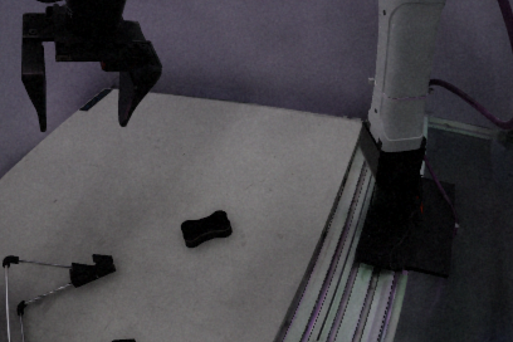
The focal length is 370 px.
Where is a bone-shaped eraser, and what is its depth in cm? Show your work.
Location: (215, 226)
Endpoints: (183, 236), (229, 221)
Size in pixels = √((229 − 183)² + (236 − 221)²) = 48 px
Real size ≈ 7.1 cm
Distance from the camera = focal length × real size / size in pixels = 370 × 7.1 / 48 = 54.7 cm
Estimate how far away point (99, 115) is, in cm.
89.0
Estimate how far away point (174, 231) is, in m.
0.569
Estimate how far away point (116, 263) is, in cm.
53.8
